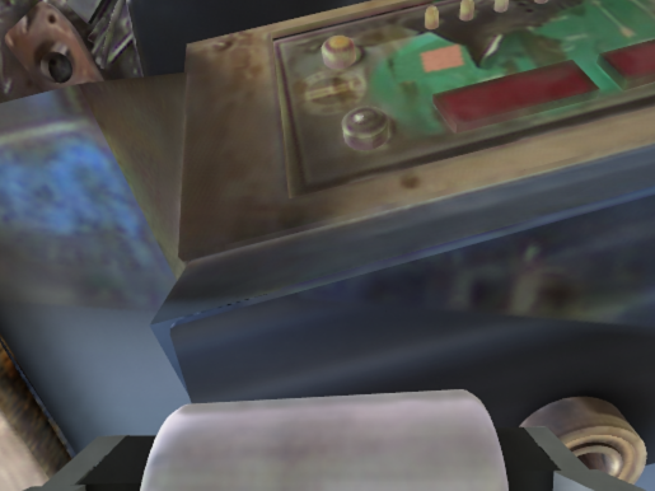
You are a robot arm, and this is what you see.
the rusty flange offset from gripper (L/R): 0.202 m to the left
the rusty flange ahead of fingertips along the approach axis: 0.227 m
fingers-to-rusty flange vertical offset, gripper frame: 0.166 m up
